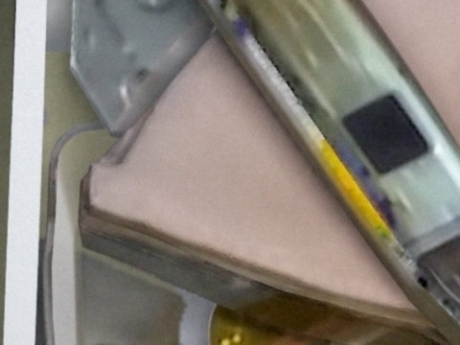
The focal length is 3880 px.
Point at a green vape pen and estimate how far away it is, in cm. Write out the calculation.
Pixel: (379, 131)
Endpoints: (309, 161), (421, 84)
Size in the image = sqrt((421 - 309)**2 + (161 - 84)**2) = 136 px
Real size ~ 2.7 cm
Distance = focal length * real size / size in the image = 3880 * 2.7 / 136 = 77.0 cm
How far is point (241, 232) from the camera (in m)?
0.77
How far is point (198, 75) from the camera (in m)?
0.79
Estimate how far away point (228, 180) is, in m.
0.78
